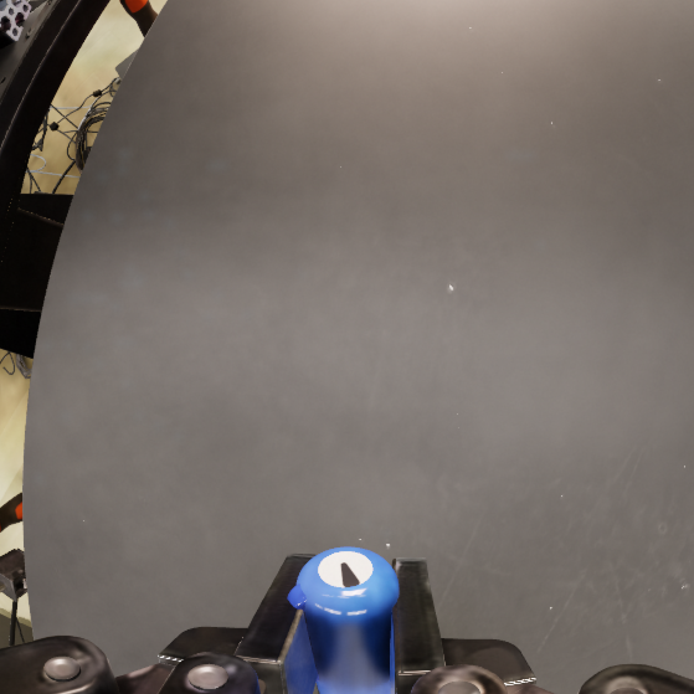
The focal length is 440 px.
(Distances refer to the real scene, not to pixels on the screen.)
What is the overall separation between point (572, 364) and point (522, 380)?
26 millimetres

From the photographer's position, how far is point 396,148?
0.615 feet

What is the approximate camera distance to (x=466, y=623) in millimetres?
186

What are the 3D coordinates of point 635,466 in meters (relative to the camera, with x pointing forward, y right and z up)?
(0.178, 0.140, -0.060)

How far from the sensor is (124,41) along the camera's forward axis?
0.989 metres

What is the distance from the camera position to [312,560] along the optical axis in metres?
0.070

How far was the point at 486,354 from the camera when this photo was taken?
0.185m

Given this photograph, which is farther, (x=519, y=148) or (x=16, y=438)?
(x=16, y=438)

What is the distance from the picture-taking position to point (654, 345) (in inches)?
6.94

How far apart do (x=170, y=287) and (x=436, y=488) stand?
154 millimetres

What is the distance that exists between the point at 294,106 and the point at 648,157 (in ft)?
0.605

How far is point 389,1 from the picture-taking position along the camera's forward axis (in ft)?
0.613

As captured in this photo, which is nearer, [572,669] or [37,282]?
[572,669]

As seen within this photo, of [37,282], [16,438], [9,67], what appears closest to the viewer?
[9,67]

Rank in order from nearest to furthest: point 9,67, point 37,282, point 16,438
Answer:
1. point 9,67
2. point 37,282
3. point 16,438

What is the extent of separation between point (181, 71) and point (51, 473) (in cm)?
23.5

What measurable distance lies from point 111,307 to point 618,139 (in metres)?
0.273

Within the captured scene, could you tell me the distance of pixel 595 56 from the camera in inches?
6.94

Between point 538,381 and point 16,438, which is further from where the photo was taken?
point 16,438

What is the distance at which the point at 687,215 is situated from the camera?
0.568ft

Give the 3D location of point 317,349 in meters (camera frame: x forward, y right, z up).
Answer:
(0.191, -0.013, -0.001)

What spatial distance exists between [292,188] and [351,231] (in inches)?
1.39

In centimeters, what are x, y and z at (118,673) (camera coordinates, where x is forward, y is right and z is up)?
(20.7, -15.6, -21.3)
